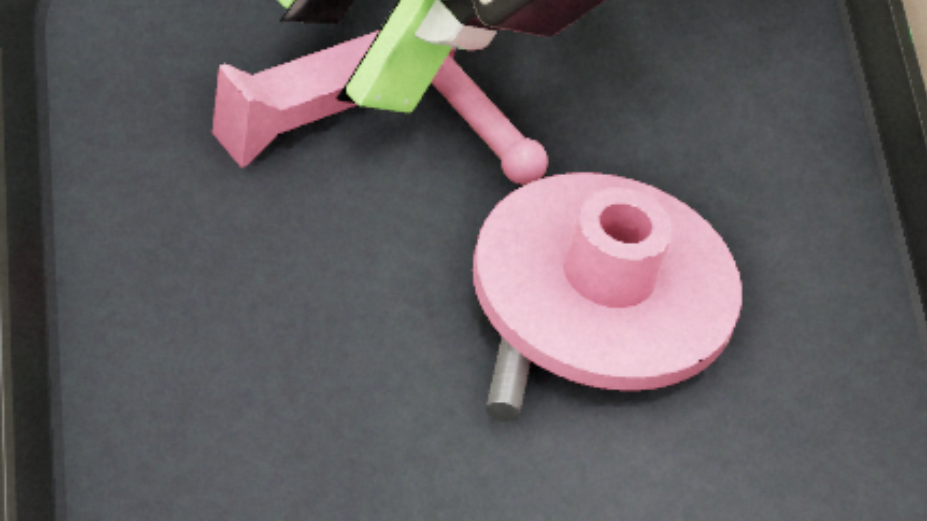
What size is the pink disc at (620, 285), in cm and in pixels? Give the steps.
True size ≈ 7.3 cm
Opposite edges: (478, 239), (735, 324)
Size in the image = √((735 − 478)² + (324 − 239)²) = 271 px
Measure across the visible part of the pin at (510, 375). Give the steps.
True size ≈ 2.0 cm
Opposite edges: (500, 421), (516, 349)
Size in the image = √((516 − 500)² + (421 − 349)²) = 74 px
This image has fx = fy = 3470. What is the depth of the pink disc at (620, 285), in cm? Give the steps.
Depth = focal length × true size ÷ size in the image = 3470 × 7.3 ÷ 271 = 93.5 cm
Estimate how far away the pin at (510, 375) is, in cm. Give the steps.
Depth = focal length × true size ÷ size in the image = 3470 × 2.0 ÷ 74 = 93.8 cm
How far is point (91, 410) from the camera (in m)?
0.919
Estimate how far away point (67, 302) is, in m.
0.942
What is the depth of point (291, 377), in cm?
93.0
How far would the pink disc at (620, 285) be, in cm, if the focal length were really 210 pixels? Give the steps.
Depth = focal length × true size ÷ size in the image = 210 × 7.3 ÷ 271 = 5.7 cm
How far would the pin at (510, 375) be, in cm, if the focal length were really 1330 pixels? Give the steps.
Depth = focal length × true size ÷ size in the image = 1330 × 2.0 ÷ 74 = 35.9 cm
